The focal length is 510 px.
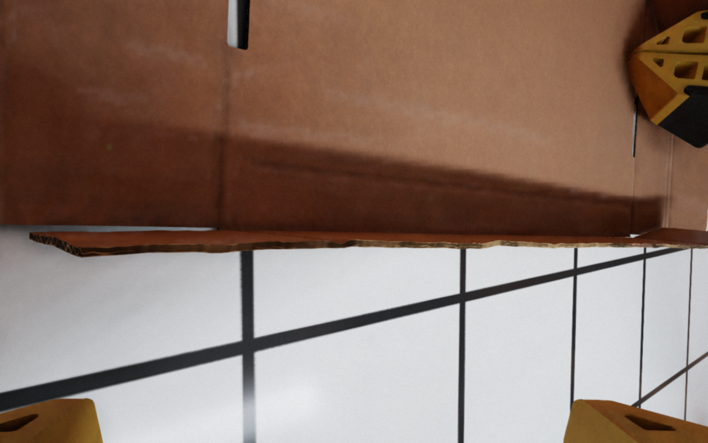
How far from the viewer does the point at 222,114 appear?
0.441ft

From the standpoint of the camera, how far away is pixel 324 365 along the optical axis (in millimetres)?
164

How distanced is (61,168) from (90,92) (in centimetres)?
1.8

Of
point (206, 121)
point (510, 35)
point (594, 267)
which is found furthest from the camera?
point (594, 267)

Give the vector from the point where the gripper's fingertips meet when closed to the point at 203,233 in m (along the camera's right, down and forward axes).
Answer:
(-0.031, -0.034, 0.020)

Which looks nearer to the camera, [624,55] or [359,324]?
[359,324]

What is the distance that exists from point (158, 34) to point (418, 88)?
0.308 feet

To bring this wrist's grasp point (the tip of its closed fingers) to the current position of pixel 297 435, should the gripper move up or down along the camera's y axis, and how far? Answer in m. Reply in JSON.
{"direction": "down", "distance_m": 0.030}

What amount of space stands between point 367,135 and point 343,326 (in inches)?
2.50

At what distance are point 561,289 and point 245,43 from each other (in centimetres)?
20.6

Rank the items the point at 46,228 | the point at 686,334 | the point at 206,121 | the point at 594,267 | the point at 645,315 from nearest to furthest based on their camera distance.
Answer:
the point at 46,228 < the point at 206,121 < the point at 594,267 < the point at 645,315 < the point at 686,334

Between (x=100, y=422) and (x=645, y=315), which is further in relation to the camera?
(x=645, y=315)

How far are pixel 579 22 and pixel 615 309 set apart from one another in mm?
171

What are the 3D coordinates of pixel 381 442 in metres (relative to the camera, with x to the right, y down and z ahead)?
(0.010, 0.079, 0.183)

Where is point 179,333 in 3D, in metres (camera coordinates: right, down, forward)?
(-0.045, 0.029, 0.132)

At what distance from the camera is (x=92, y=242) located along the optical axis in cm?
7.9

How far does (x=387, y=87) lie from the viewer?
174 millimetres

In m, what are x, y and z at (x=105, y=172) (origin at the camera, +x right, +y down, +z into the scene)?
(-0.056, -0.011, 0.115)

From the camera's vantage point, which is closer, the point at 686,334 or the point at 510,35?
the point at 510,35

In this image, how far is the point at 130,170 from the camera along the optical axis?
0.119 m

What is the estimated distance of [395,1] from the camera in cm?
17.5

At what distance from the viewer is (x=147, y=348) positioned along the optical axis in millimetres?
127

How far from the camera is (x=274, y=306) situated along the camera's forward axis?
0.150 metres

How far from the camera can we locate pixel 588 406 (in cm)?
8.8

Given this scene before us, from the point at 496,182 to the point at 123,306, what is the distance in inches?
6.14

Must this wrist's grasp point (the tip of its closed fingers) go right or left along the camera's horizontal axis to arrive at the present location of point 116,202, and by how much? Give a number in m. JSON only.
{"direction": "left", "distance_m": 0.051}

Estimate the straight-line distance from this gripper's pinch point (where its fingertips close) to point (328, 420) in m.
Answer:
0.078
